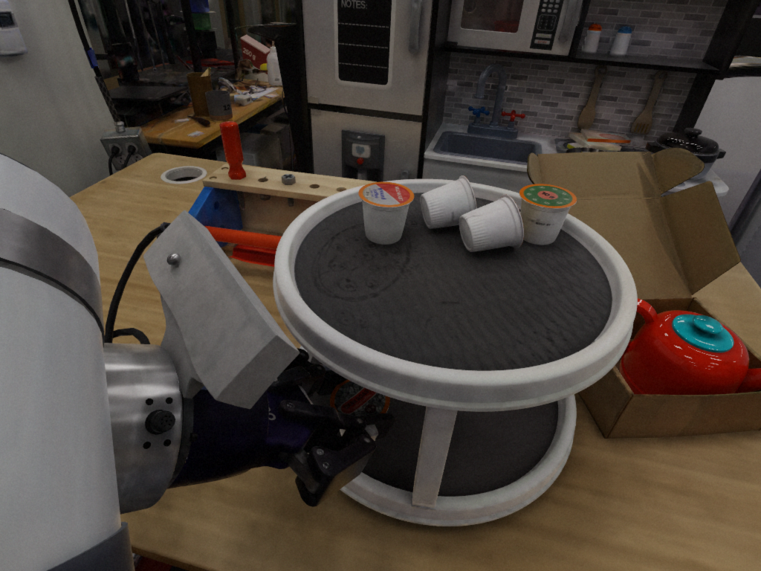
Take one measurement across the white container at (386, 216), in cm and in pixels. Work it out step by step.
Actual span ≈ 5.9 cm
Edge pixels: (386, 182), (386, 244)
Span in the image = 244 − 182 = 62 px
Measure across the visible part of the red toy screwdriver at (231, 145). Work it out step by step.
Actual span ≈ 8.2 cm
Edge pixels: (228, 121), (237, 179)
Span in the image = √((237 − 228)² + (179 − 121)²) = 59 px
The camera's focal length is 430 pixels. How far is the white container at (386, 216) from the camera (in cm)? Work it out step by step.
Distance from the camera = focal length × actual span ÷ span in the image = 430 × 5.9 ÷ 62 = 40.9 cm
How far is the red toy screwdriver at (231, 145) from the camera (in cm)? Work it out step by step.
Distance from the camera = focal length × actual span ÷ span in the image = 430 × 8.2 ÷ 59 = 59.8 cm
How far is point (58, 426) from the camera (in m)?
0.103
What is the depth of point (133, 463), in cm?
20.0
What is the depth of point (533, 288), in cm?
36.1
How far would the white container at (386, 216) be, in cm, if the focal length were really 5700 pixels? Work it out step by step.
Distance from the camera = focal length × actual span ÷ span in the image = 5700 × 5.9 ÷ 62 = 542.4 cm
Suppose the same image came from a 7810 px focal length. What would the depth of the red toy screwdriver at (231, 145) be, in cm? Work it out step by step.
Distance from the camera = focal length × actual span ÷ span in the image = 7810 × 8.2 ÷ 59 = 1085.5 cm
